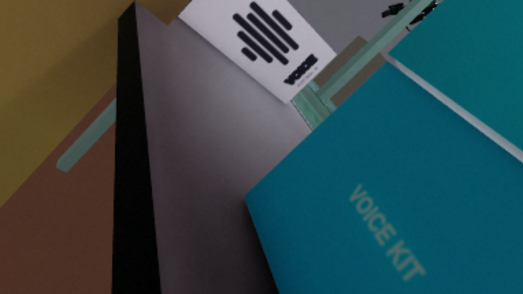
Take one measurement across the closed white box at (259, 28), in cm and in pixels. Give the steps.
True span: about 10.8 cm
Edge pixels: (230, 58), (287, 1)
Span in the image = sqrt((287 - 230)^2 + (58 - 1)^2) = 81 px
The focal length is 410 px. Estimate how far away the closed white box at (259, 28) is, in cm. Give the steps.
Distance from the camera = focal length * true span / span in the image = 410 * 10.8 / 81 = 54.7 cm
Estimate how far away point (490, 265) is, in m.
0.132
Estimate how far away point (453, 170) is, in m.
0.158
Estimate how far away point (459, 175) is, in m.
0.156
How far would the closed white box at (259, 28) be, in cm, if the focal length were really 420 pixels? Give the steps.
Distance from the camera = focal length * true span / span in the image = 420 * 10.8 / 81 = 56.0 cm
